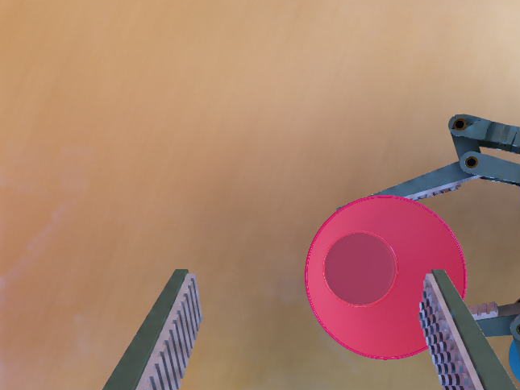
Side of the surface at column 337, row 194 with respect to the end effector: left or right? right
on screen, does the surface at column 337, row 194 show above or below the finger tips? above
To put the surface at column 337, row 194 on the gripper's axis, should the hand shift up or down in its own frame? down
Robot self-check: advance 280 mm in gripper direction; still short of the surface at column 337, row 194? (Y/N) N
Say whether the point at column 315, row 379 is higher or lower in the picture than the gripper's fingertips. lower
